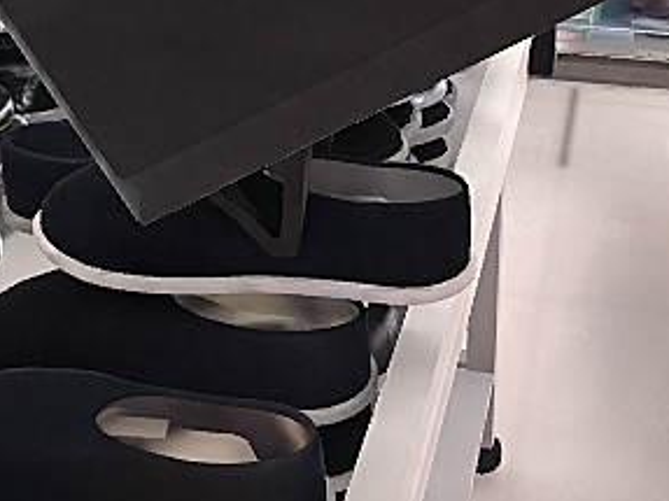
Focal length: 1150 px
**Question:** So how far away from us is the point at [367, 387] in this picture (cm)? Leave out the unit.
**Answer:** 68.4

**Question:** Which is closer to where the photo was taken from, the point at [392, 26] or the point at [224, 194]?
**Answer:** point at [392, 26]

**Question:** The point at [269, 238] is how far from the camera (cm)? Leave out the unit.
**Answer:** 62.4

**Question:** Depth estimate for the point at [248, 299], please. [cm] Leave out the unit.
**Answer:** 71.0

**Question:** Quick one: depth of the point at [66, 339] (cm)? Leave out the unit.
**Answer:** 68.2

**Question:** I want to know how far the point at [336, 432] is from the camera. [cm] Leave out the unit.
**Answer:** 68.6

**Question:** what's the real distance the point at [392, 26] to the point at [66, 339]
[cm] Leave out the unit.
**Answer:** 46.2

